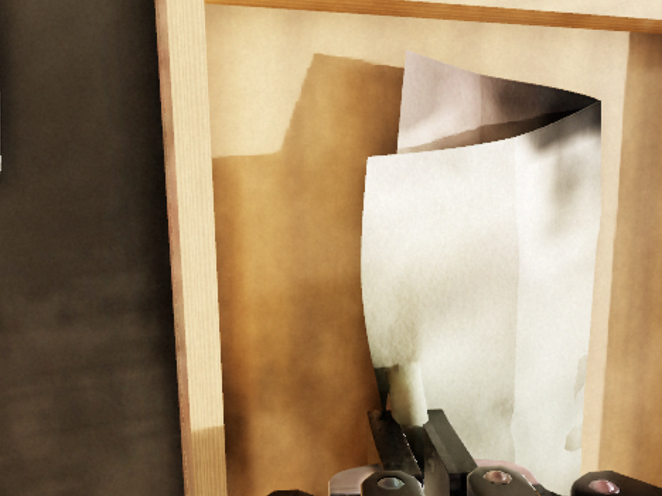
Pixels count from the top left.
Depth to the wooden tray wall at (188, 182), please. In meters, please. 0.145 meters
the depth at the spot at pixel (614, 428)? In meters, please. 0.222 meters
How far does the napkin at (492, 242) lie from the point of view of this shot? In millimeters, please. 171 millimeters
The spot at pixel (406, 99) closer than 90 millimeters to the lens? no
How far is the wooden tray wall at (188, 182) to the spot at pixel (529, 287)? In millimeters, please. 99 millimeters
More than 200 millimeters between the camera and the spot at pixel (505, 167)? no
